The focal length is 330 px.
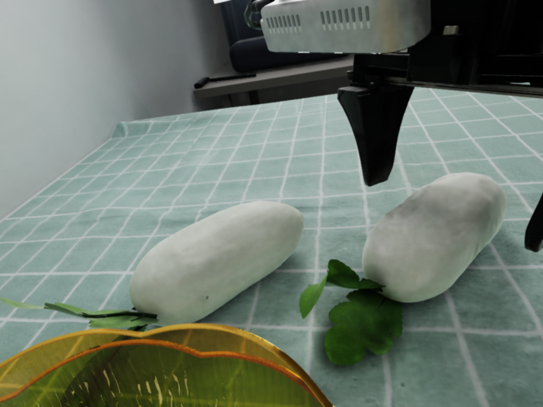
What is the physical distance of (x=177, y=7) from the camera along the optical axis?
89.5 centimetres

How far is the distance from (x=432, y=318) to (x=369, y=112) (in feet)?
0.426

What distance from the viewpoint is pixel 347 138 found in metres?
0.410

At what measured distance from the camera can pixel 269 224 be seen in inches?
8.64

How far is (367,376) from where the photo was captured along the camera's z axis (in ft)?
0.552

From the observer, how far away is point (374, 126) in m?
0.223

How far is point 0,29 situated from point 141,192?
29.0 centimetres

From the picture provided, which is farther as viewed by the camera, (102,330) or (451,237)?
(451,237)

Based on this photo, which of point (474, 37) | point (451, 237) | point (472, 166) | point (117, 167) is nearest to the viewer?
point (474, 37)

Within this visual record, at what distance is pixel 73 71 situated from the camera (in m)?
0.533

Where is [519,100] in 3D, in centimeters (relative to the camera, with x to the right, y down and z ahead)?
(30.6, -12.6, 41.2)

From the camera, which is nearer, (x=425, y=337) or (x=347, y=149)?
(x=425, y=337)

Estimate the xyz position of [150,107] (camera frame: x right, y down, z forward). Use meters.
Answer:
(-0.275, -0.218, 0.744)

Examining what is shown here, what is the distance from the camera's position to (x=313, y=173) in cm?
35.3

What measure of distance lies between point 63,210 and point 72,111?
22.6cm

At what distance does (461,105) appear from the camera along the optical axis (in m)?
0.433

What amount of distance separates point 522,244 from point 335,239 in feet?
0.404
